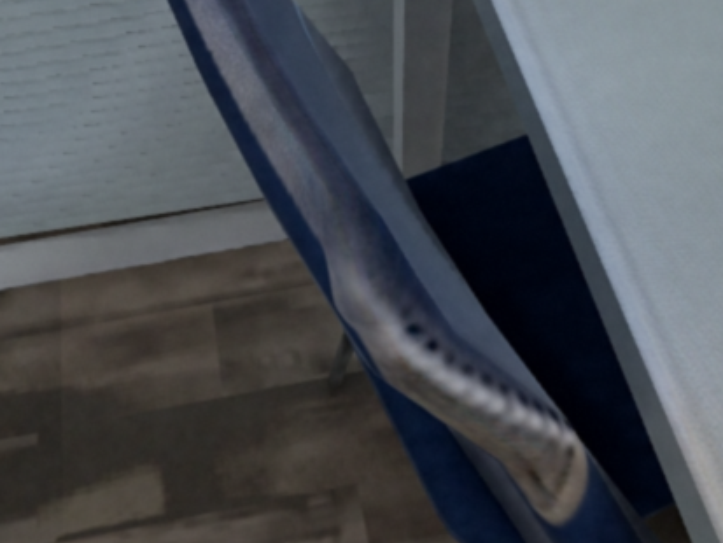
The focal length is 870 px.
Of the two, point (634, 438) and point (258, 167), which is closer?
point (258, 167)

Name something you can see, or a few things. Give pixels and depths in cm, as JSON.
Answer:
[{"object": "blue chair", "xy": [578, 486], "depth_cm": 39.5}]

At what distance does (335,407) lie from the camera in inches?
46.39

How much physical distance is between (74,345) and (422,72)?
0.64m

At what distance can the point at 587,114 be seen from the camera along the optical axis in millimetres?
465

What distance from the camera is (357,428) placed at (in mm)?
1161

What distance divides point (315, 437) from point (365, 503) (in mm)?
111

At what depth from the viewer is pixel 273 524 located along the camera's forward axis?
1094 millimetres

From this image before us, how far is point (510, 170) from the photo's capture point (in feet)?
2.70

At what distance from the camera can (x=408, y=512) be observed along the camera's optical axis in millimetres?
1099

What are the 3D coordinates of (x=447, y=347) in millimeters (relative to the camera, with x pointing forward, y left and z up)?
(356, -35, -31)

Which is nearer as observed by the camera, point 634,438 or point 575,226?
point 575,226

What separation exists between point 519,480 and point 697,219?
0.511ft

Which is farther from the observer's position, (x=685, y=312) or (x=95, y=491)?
(x=95, y=491)

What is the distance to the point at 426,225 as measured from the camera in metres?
0.65

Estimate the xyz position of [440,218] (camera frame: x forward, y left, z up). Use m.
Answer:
(0.795, -0.072, 0.049)

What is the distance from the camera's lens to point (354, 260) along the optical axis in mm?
342

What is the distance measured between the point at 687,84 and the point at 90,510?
3.019 ft
